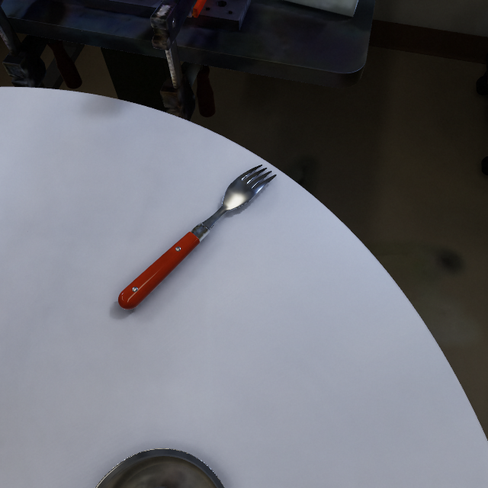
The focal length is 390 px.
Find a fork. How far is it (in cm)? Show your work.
Pixel: (172, 257)
Opposite edges: (121, 306), (265, 167)
Apparent size = √((265 - 121)² + (306 - 167)²) = 200 px
Physical size ≈ 18.9 cm
Depth = focal length · physical size / apparent size = 390 · 18.9 / 200 = 36.9 cm
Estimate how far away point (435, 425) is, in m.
0.296
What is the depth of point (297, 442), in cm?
28.9
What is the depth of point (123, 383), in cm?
30.6
